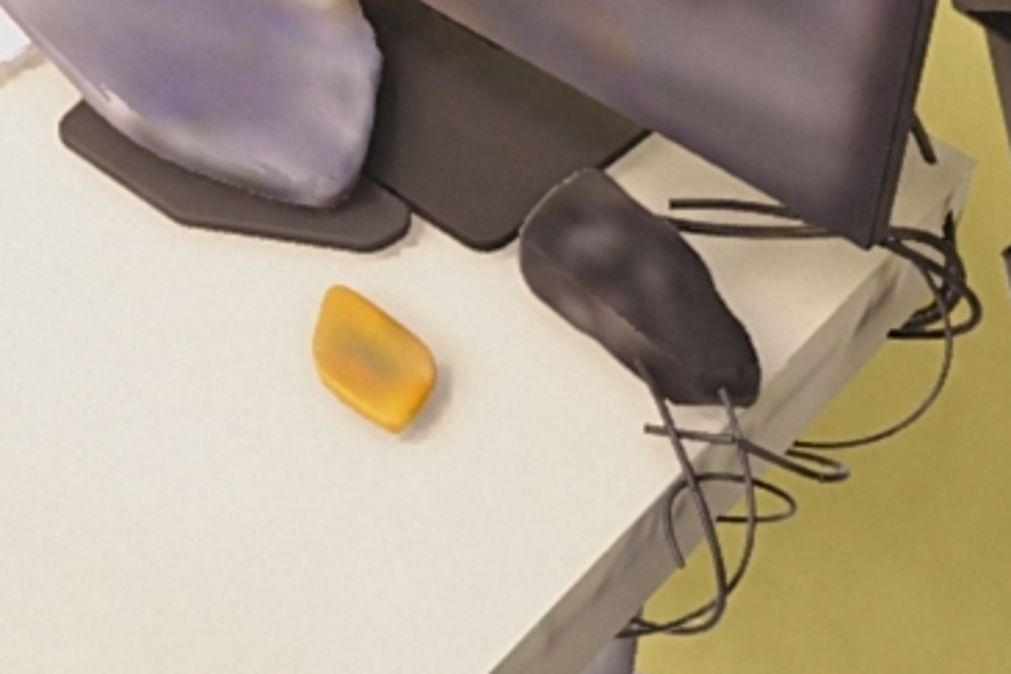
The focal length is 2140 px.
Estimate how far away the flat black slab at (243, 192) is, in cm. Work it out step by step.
Actual size: about 15.6 cm
Endpoints: (61, 141), (403, 237)
Size in pixels = sqrt((403 - 61)^2 + (237 - 141)^2) = 355 px
Distance = focal length * actual size / size in pixels = 2140 * 15.6 / 355 = 94.0 cm
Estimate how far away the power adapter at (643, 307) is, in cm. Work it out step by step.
Actual size: about 5.3 cm
Endpoints: (607, 351), (693, 247)
Size in pixels = sqrt((693 - 607)^2 + (351 - 247)^2) = 135 px
Distance = focal length * actual size / size in pixels = 2140 * 5.3 / 135 = 84.0 cm
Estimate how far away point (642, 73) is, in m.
0.825
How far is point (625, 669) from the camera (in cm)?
116.4
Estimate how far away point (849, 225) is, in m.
0.797
